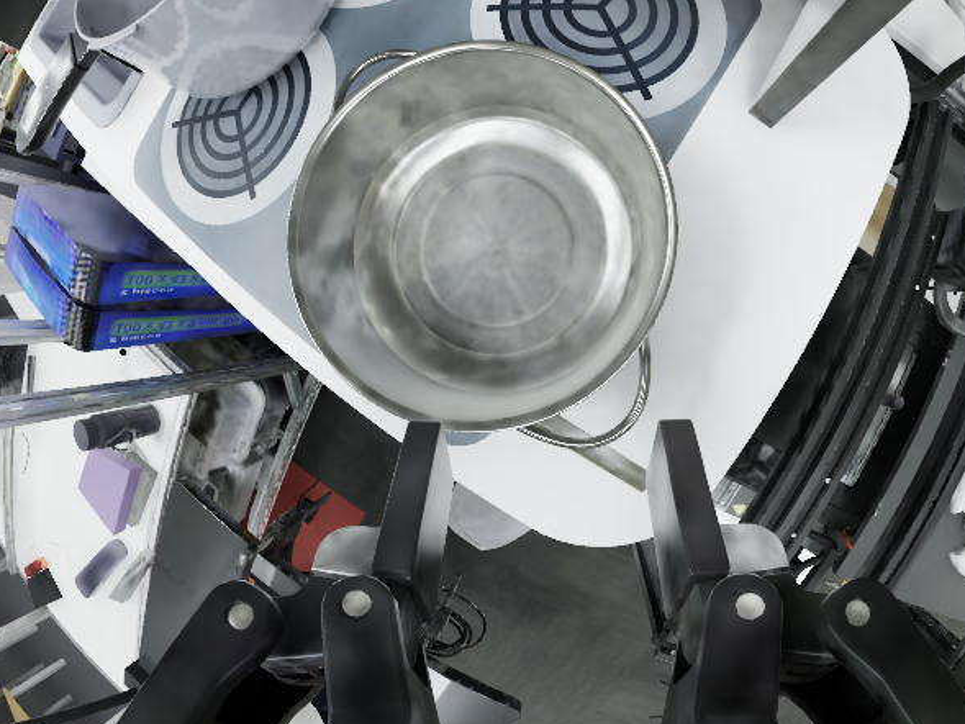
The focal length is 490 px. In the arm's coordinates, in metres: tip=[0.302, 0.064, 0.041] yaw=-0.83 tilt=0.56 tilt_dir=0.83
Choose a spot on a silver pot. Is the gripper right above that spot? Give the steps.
Silver pot: at (526, 248)
Spot straight below the gripper: (559, 388)
Offset right in the picture: about -0.013 m
Offset up in the picture: about 0.055 m
Picture right, in the arm's axes = (cos(yaw), sin(yaw)) = (cos(-0.83), sin(-0.83)) = (0.675, -0.738)
Picture up, in the arm's axes = (-sin(yaw), cos(yaw)) = (0.738, 0.675)
Move = offset right * picture right + offset up * picture up = -0.013 * (0.675, -0.738) + 0.055 * (0.738, 0.675) = (0.032, 0.047) m
Target = tip + move = (0.302, 0.064) + (0.032, 0.047) = (0.334, 0.111) m
Length of the move = sqrt(0.032^2 + 0.047^2) = 0.057 m
Lined up (within 0.02 m)? 0.057 >= 0.02, so no
